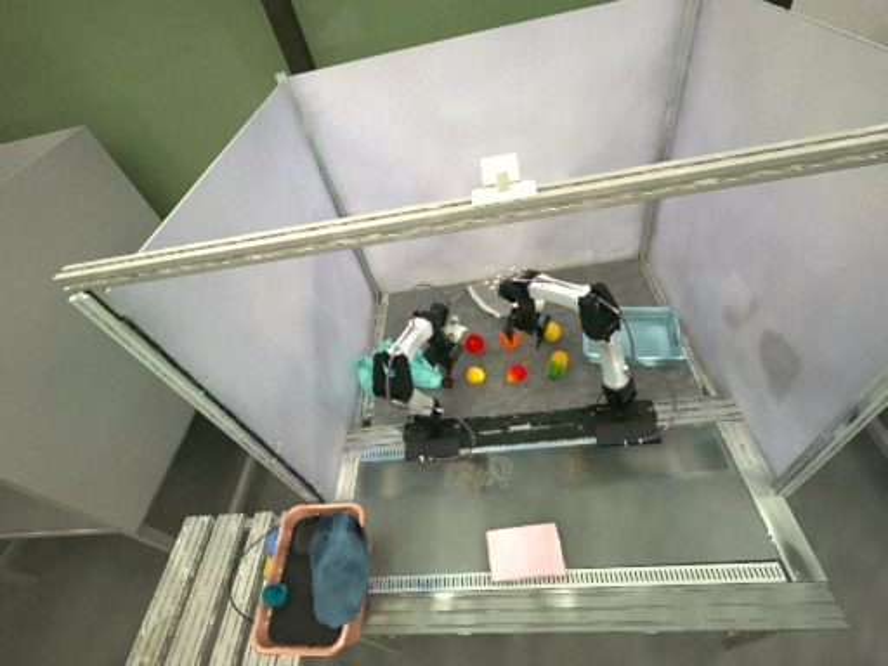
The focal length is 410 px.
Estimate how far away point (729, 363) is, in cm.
128.5
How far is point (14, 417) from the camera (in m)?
1.146
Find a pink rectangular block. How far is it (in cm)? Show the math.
Location: (505, 545)
Opposite edges: (489, 557), (559, 548)
Apparent size = sqrt((559 - 489)^2 + (557 - 548)^2) = 71 px
Actual size: about 18.6 cm
Distance = focal length * actual size / apparent size = 410 * 18.6 / 71 = 107.4 cm
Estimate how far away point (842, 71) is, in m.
0.762
